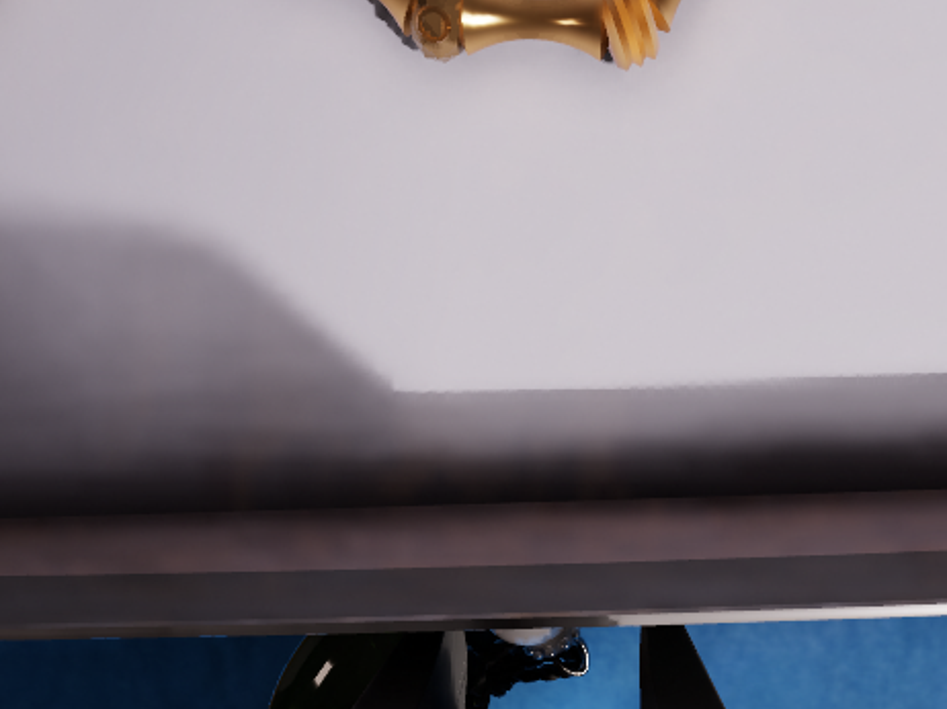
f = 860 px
**Question:** how much further does the gripper need to advance to be level with the gold bracelet near x=613, y=11
(in cm)
**Answer:** about 3.3 cm

**Question:** how much further does the gripper need to advance to be level with the spot at pixel x=363, y=191
(in cm)
**Answer:** about 3.3 cm

**Question:** how far left-right is the gold bracelet near x=613, y=11 relative to the hand
(in cm)
**Answer:** 0.8 cm right

